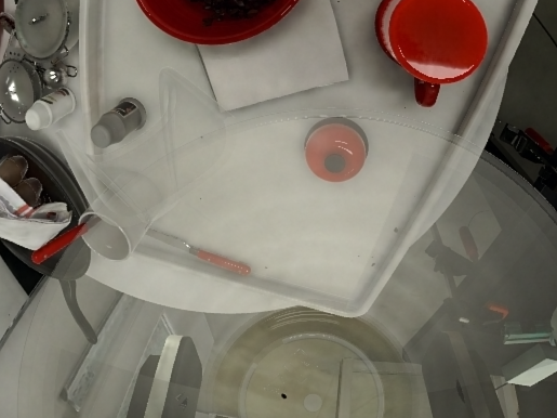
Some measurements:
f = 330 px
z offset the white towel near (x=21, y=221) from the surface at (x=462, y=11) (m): 0.24
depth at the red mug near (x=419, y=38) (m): 0.21
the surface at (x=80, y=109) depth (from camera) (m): 0.39
